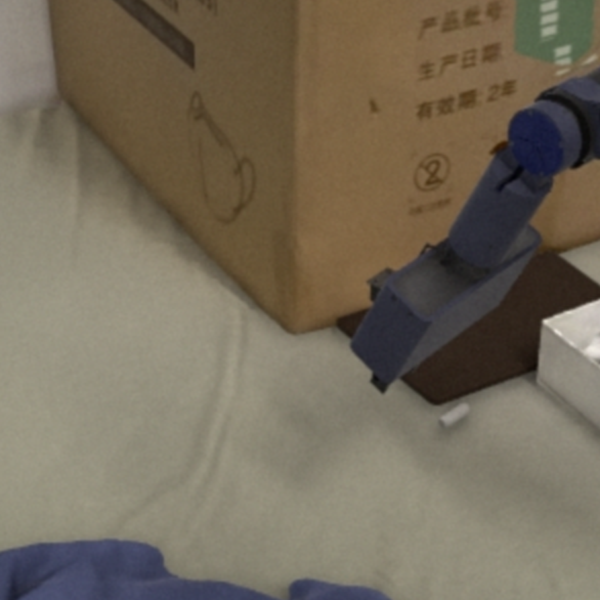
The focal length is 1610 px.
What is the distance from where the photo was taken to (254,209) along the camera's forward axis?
1565mm

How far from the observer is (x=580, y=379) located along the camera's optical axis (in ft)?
4.693

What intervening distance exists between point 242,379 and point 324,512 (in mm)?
201

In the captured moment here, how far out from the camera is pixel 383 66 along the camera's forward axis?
4.768 feet

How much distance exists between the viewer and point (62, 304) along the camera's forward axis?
1.605 meters

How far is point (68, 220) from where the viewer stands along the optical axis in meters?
1.742

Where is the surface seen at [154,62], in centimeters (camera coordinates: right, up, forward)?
(-15.1, 24.6, 168.9)

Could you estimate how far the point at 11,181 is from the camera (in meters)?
1.815

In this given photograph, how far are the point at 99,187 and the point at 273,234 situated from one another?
1.086 feet

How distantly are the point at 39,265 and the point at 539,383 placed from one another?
53.2 centimetres

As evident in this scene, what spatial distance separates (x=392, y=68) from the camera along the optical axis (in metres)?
1.458

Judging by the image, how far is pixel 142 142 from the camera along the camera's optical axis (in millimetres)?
1771

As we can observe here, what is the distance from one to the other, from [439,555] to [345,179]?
38.3cm

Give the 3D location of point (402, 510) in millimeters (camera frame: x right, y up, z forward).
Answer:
(86, -177, 1344)

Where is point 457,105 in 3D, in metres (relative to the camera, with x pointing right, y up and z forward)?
(0.146, 0.180, 1.514)

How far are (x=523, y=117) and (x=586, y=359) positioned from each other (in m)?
0.362

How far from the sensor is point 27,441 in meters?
1.425

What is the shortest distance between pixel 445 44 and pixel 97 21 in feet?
1.609
